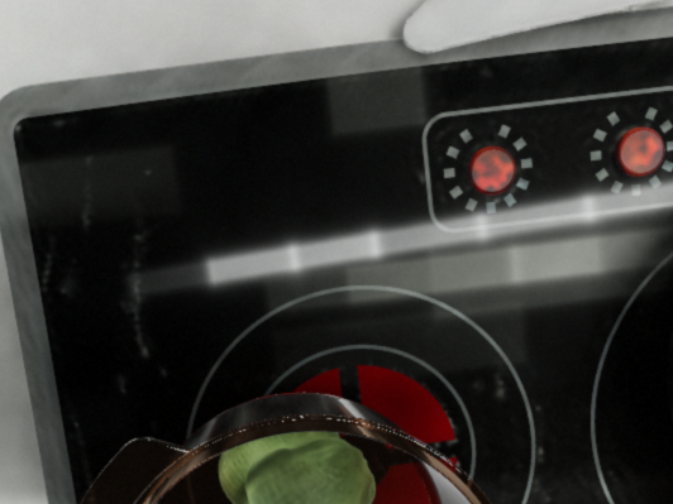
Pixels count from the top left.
**Along the viewing direction, how far away is point x=420, y=132 (cm)? Round it. Leave out the unit.**
17

**Point x=233, y=294 — depth (cm)? Round it. Leave out the unit.**
16

**Roughly how far is point x=246, y=234 from point x=635, y=212 in the actual scene (cm)? Round it. Leave out the unit.**
10

**What's the depth of point x=491, y=260 in this frame (cm)? Round it. Leave out the unit.**
17

**please estimate depth for point x=246, y=234
Report lengths in cm. Round it. Leave out the unit.**
16

**depth from camera for point x=566, y=375
Report lengths in cm. Round it. Leave out the unit.**
17

**Please estimate how far point x=491, y=260 lies from point x=144, y=389. Report lengths in cm. Round it. Leave out the unit.**
9

**Give me the depth of point x=635, y=212. Report lengths in cm. Round it. Leave out the unit.**
17

